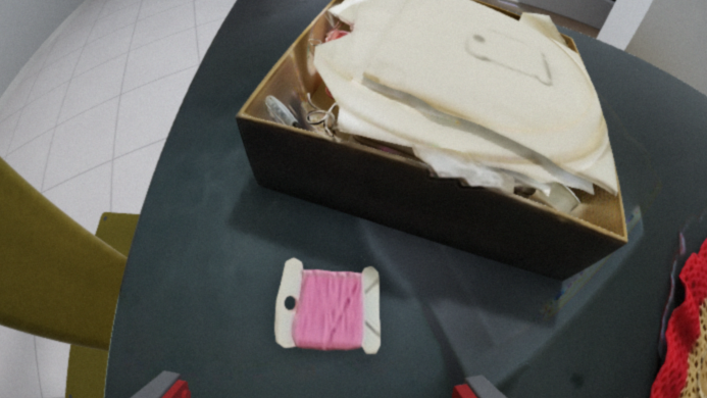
**Grasp planning: width of the pink floss card? A rough figure will do. Reply in plain English.**
Best guess: 4 centimetres.

**Distance of the pink floss card from the lens? A rough figure will do. Reply in plain English.**
It's about 12 centimetres away.

